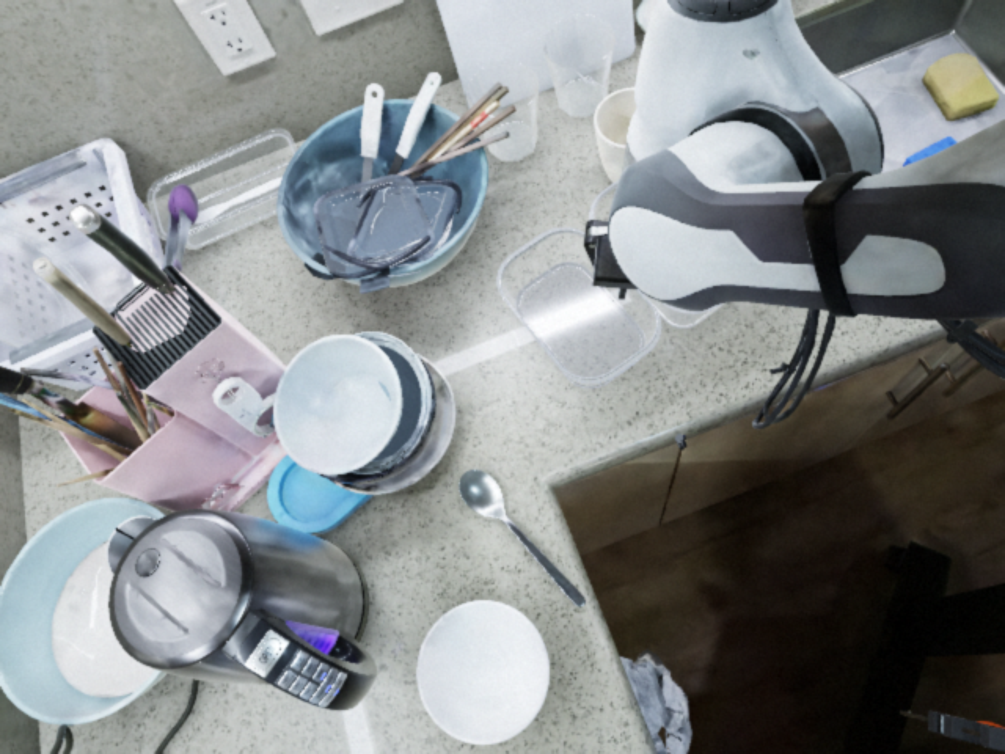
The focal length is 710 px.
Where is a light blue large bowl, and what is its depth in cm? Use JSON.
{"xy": [29, 666], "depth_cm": 73.3}
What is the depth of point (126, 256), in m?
0.60
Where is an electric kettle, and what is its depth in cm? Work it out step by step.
Location: (192, 613)
Edge pixels: (226, 682), (262, 518)
Size in pixels = √((262 − 226)² + (682 − 518)²) = 168 px
Physical size ≈ 13.6 cm
Distance from the camera = focal length × physical size ÷ size in pixels = 710 × 13.6 ÷ 168 = 57.5 cm
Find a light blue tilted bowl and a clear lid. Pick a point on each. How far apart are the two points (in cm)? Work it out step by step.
Light blue tilted bowl: at (330, 406), depth ≈ 81.1 cm
Clear lid: at (330, 225), depth ≈ 85.3 cm
Offset across the image ≈ 21.5 cm
Depth offset = 85.3 − 81.1 = 4.2 cm
Total distance = √(offset across the image² + depth offset²) = √(21.5² + 4.2²) = 21.9 cm
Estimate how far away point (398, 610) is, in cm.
76.4
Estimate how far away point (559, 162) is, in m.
0.95
